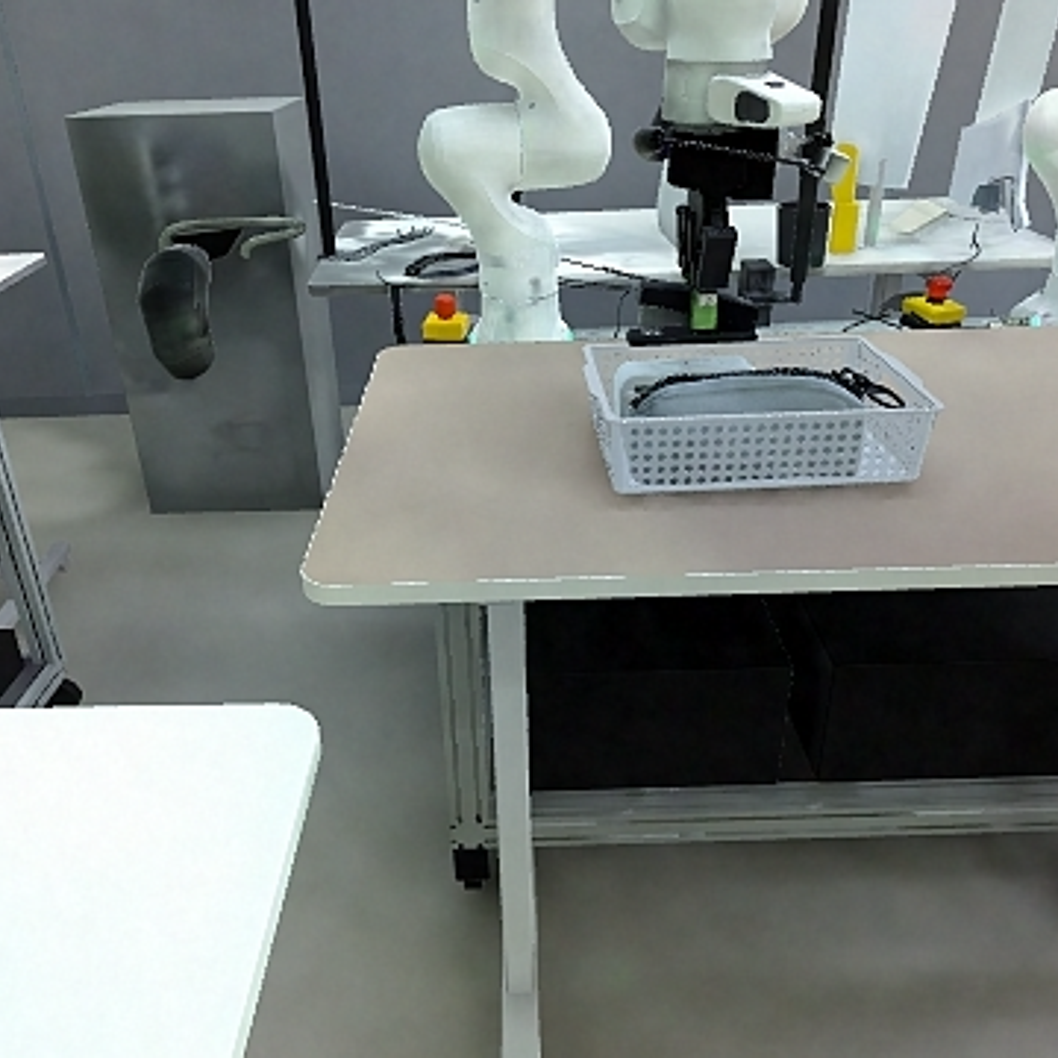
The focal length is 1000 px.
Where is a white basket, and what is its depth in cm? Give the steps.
Location: (621, 451)
Edge pixels: (594, 419), (942, 406)
Span in the image = √((942 − 594)² + (419 − 406)²) = 348 px
Actual span ≈ 29.8 cm
Depth = focal length × actual span ÷ span in the image = 1000 × 29.8 ÷ 348 = 85.6 cm
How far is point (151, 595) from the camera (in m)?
2.491
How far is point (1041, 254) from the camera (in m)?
1.819
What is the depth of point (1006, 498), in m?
0.861
